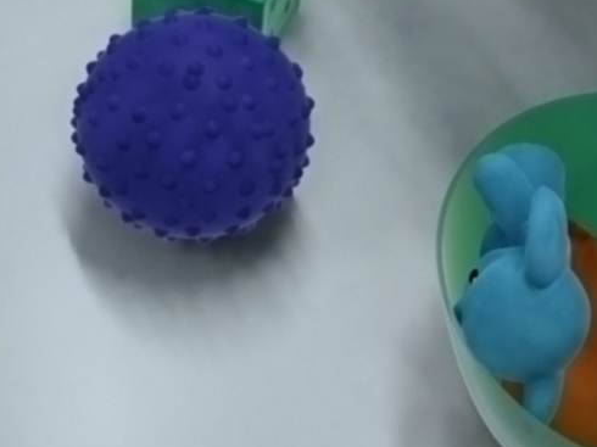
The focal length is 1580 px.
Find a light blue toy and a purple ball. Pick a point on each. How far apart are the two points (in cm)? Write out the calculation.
Light blue toy: pixel (534, 299), depth ≈ 46.5 cm
Purple ball: pixel (174, 85), depth ≈ 53.3 cm
Offset across the image ≈ 13.3 cm
Depth offset = 53.3 − 46.5 = 6.8 cm
Straight-line distance = √(offset across the image² + depth offset²) = √(13.3² + 6.8²) = 14.9 cm
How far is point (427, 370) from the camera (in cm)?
56.9
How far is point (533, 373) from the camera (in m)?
0.47
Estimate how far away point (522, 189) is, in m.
0.50
